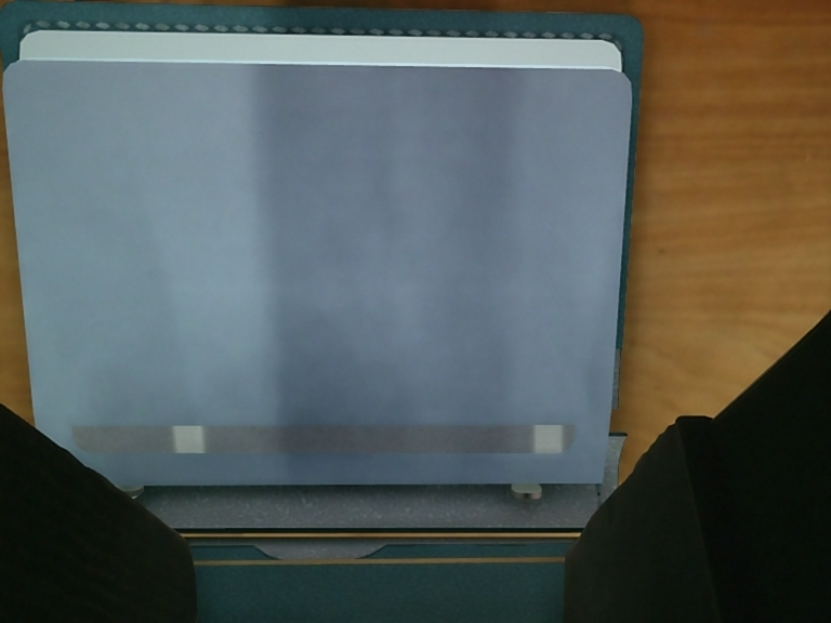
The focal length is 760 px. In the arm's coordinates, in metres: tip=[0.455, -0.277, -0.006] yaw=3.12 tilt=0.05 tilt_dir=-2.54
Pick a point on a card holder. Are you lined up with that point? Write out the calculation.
Card holder: pixel (137, 164)
Spot straight below the gripper: (380, 417)
Error right in the picture ≈ -0.037 m
Error up in the picture ≈ 0.042 m
Picture right, in the arm's axes = (cos(yaw), sin(yaw)) = (cos(3.12), sin(3.12)) = (-1.000, 0.022)
Picture up, in the arm's axes = (-sin(yaw), cos(yaw)) = (-0.022, -1.000)
Move = error right × picture right + error up × picture up = -0.037 × (-1.000, 0.022) + 0.042 × (-0.022, -1.000) = (0.036, -0.043) m
Goal = tip + move = (0.455, -0.277) + (0.036, -0.043) = (0.491, -0.320) m
Distance to move = √(0.036² + (-0.043)²) = 0.056 m
Lined up (within 0.02 m)? 0.056 ≥ 0.02, so no
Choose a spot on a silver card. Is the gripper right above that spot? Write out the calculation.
Silver card: pixel (486, 439)
Spot straight below the gripper: (380, 417)
Error right in the picture ≈ 0.019 m
Error up in the picture ≈ -0.004 m
Picture right, in the arm's axes = (cos(yaw), sin(yaw)) = (cos(3.12), sin(3.12)) = (-1.000, 0.022)
Picture up, in the arm's axes = (-sin(yaw), cos(yaw)) = (-0.022, -1.000)
Move = error right × picture right + error up × picture up = 0.019 × (-1.000, 0.022) + (-0.004) × (-0.022, -1.000) = (-0.019, 0.004) m
Goal = tip + move = (0.455, -0.277) + (-0.019, 0.004) = (0.436, -0.273) m
Distance to move = √((-0.019)² + 0.004²) = 0.019 m
Lined up (within 0.02 m)? 0.019 < 0.02, so yes
